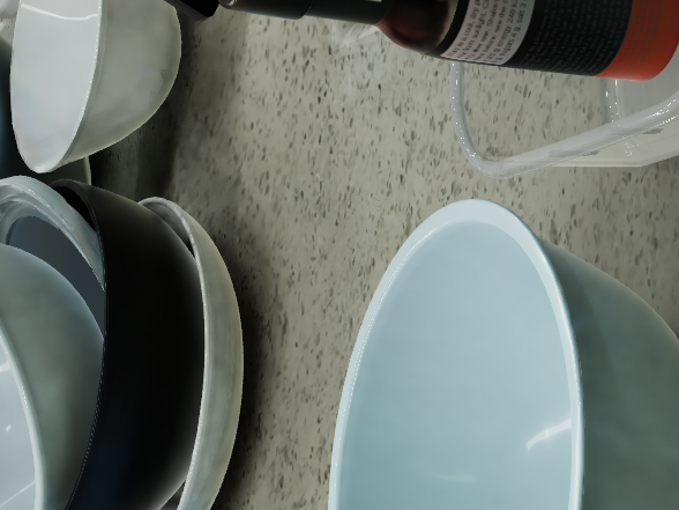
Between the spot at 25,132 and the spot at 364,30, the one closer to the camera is the spot at 364,30.
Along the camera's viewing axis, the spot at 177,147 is 1.51 m out.
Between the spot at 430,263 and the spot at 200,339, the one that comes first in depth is the spot at 430,263.
